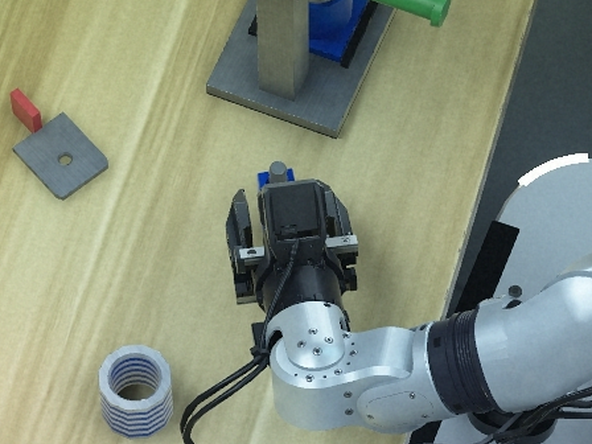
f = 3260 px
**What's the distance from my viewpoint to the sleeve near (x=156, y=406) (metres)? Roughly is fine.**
2.1 m.

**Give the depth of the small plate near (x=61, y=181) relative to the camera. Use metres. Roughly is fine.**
2.2 m.

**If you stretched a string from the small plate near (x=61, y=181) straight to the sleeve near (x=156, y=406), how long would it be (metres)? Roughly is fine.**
0.2 m.

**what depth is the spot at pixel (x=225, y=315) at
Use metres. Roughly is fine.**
2.1 m.

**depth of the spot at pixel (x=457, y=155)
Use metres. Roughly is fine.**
2.2 m.

